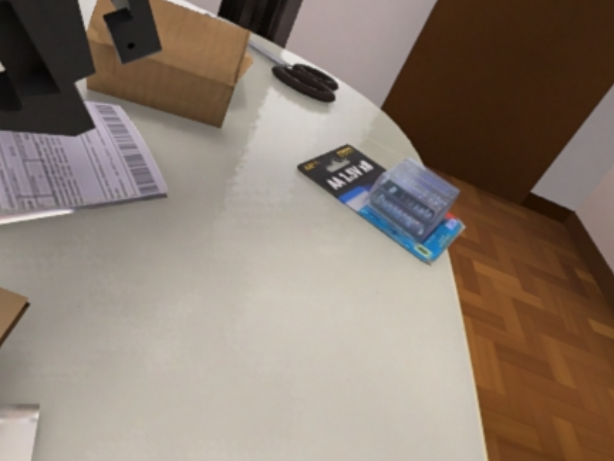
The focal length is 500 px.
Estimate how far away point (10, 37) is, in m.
0.12
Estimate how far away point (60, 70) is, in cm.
12.4
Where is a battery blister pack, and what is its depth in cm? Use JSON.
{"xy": [410, 188], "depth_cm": 36.0}
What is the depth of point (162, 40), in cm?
32.5
